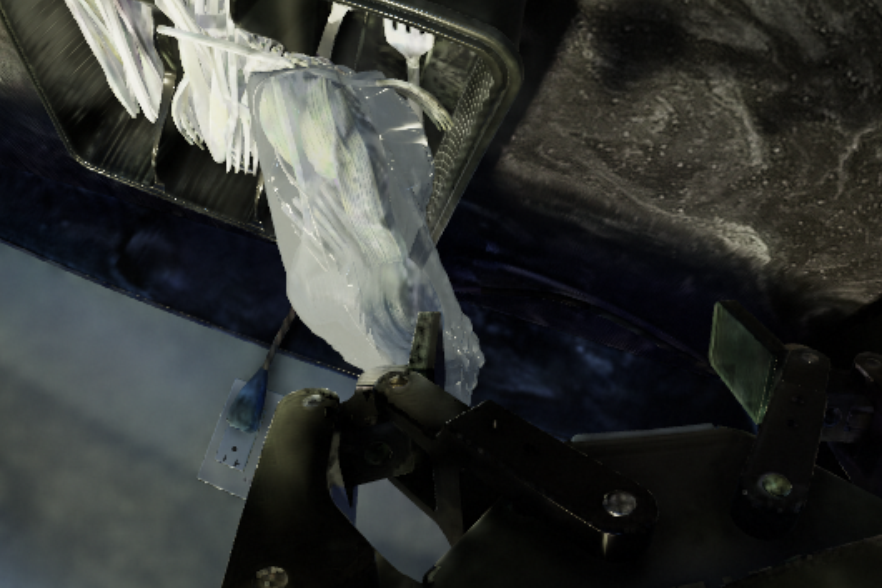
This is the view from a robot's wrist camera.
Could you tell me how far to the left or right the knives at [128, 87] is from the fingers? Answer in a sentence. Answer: To line the gripper up with the knives, it needs to move 28 cm to the left.
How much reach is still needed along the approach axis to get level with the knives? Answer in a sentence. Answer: Measured along the approach axis, the fingertips are short of the knives by 20 cm.
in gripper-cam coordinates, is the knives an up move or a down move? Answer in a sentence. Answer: From the wrist cam's viewpoint, getting the tool on the knives means going up.
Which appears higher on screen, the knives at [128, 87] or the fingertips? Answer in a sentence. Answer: The knives at [128, 87] is higher in the photo.
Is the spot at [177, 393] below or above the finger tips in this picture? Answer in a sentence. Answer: The spot at [177, 393] appears below the finger tips in the picture.
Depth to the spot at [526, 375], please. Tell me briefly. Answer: The spot at [526, 375] sits 51 cm from the camera.
